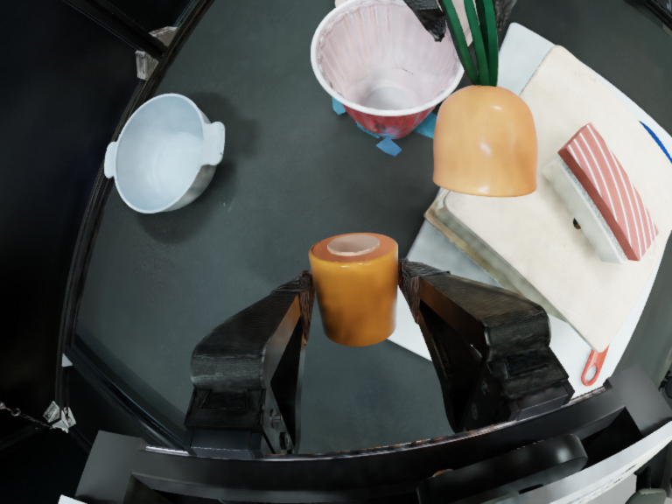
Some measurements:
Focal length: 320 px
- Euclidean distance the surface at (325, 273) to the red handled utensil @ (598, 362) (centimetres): 31.8
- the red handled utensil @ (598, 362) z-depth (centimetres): 24.2
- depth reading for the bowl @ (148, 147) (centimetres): 30.7
